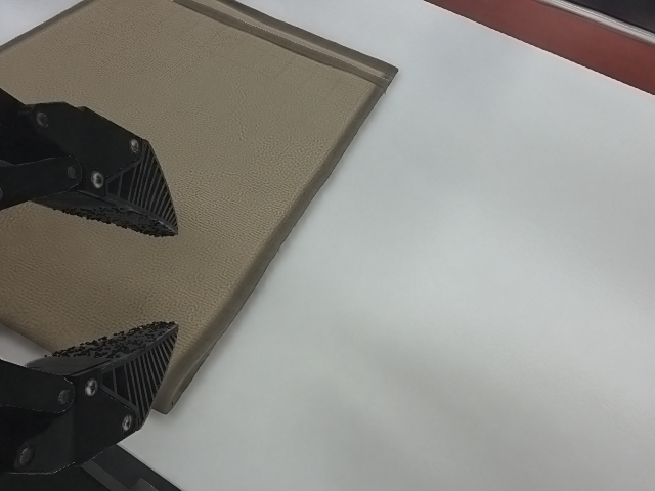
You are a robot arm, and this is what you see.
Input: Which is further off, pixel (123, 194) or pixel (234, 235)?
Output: pixel (234, 235)
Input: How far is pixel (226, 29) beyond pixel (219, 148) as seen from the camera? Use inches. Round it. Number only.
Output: 4
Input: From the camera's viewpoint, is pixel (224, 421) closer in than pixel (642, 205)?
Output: Yes.
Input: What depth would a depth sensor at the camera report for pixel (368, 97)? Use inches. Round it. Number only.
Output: 17
